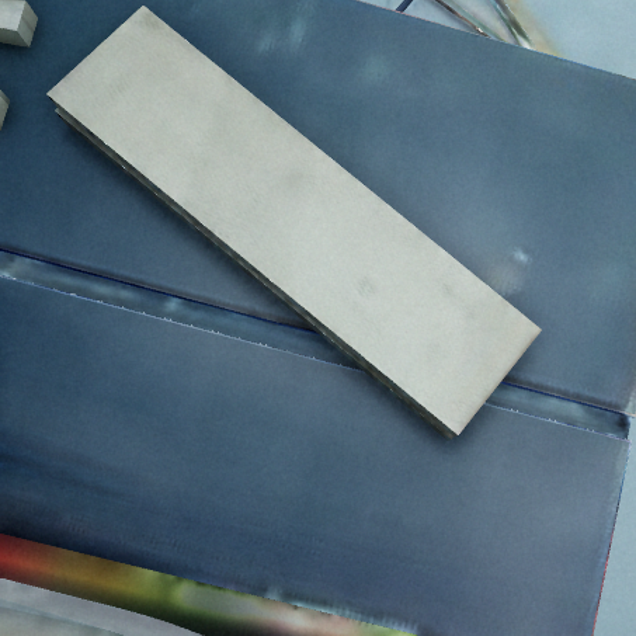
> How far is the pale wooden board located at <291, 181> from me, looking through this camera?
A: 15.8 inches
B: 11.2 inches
A
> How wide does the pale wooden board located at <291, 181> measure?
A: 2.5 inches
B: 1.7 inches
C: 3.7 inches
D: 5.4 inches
A
